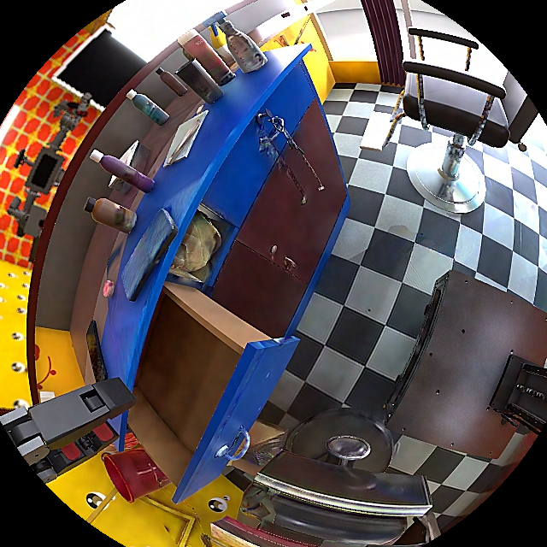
- viewer distance to the brown bottle at [104, 214]: 313 millimetres
- the dark tumbler at [207, 88] camera range: 341 millimetres
- point [339, 179] depth value: 844 millimetres
- distance camera to point [485, 384]: 343 millimetres
- the black smartphone at [93, 335] range from camera: 376 millimetres
- farthest of point [296, 231] and the blue-grey mobile phone at [164, 228]: point [296, 231]
- point [239, 301] z-depth: 572 millimetres
- point [102, 205] distance from lens: 306 millimetres
